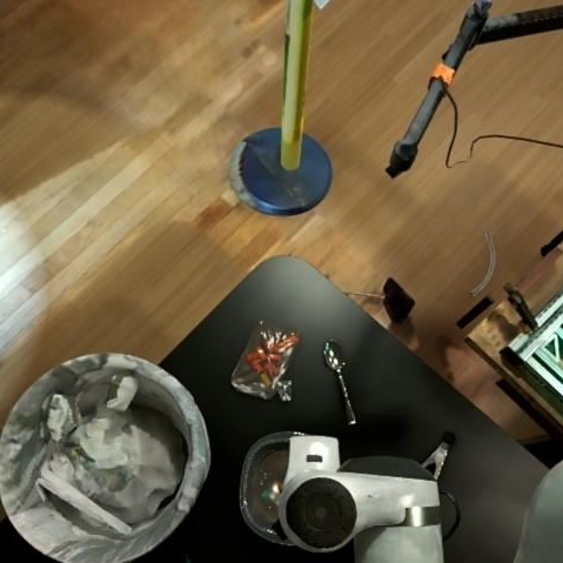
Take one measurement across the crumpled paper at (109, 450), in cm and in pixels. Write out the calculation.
True size ≈ 22.3 cm
Opposite edges: (51, 398), (164, 499)
Size in pixels = √((164 - 51)² + (499 - 398)²) = 152 px
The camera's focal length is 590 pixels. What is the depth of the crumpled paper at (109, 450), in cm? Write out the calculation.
Distance from the camera = focal length × true size / size in pixels = 590 × 22.3 / 152 = 86.6 cm
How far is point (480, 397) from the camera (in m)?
1.776
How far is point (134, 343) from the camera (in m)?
1.823
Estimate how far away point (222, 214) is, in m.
1.932
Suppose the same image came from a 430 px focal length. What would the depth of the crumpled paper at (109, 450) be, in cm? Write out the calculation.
Distance from the camera = focal length × true size / size in pixels = 430 × 22.3 / 152 = 63.1 cm
